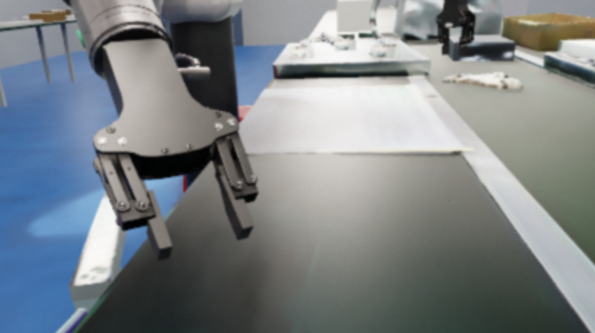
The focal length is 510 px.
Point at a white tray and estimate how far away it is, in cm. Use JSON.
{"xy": [289, 70], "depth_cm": 118.0}
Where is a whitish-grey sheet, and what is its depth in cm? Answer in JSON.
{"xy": [399, 117], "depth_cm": 80.5}
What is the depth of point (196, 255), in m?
0.407
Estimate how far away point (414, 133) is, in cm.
71.1
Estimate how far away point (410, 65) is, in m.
1.146
